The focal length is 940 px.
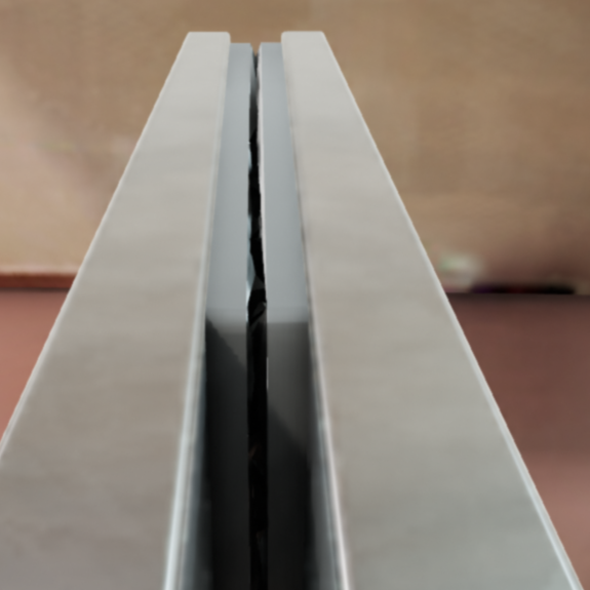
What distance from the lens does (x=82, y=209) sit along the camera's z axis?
31.0 centimetres

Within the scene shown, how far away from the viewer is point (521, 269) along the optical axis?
0.33m

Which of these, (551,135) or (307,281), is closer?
(307,281)

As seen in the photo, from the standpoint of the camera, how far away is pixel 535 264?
330 mm

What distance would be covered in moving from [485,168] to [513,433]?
0.09m

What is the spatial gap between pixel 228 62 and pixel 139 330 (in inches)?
1.81

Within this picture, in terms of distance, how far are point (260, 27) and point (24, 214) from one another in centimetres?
10.6

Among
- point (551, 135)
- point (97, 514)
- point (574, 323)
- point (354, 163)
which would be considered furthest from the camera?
point (574, 323)

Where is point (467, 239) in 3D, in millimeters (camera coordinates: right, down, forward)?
(59, -19, 321)

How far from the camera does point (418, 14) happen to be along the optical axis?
0.853ft

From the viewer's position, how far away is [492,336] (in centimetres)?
33.0

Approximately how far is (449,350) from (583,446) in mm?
275

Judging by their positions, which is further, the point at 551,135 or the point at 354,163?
the point at 551,135

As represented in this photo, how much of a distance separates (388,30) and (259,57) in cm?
18.8

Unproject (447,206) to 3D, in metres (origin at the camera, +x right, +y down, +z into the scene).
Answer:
(0.050, -0.029, 0.311)

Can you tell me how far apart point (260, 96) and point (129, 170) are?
2.0 centimetres

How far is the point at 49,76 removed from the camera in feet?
0.90

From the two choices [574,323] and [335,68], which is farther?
[574,323]

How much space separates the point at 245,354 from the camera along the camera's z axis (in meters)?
0.04

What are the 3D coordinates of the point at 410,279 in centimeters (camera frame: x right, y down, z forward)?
(0.6, -0.1, 4.6)

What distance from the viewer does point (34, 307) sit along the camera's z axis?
33.2 cm

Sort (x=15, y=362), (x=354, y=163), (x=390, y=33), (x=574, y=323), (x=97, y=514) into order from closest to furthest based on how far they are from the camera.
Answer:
1. (x=97, y=514)
2. (x=354, y=163)
3. (x=390, y=33)
4. (x=15, y=362)
5. (x=574, y=323)

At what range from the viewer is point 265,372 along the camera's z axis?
0.05 m
